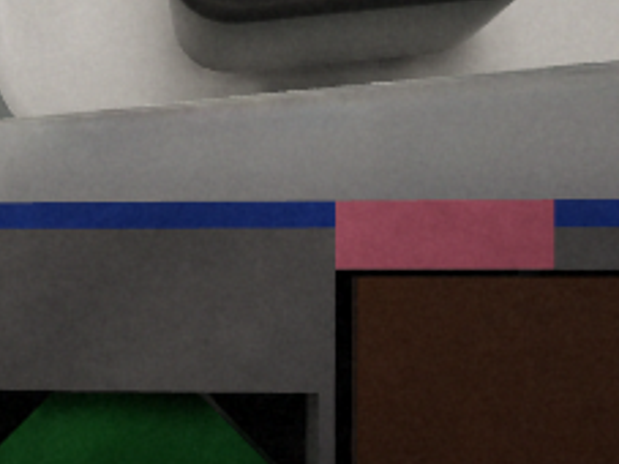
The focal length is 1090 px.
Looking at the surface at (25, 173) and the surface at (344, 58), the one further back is the surface at (344, 58).
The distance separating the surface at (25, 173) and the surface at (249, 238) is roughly 67 millimeters.
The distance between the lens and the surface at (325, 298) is 205 millimeters.
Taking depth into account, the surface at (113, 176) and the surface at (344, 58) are 537 millimeters apart.
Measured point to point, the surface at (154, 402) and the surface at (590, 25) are 652 millimeters apart.
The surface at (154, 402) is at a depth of 211 millimeters.
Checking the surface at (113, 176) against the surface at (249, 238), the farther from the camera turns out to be the surface at (113, 176).
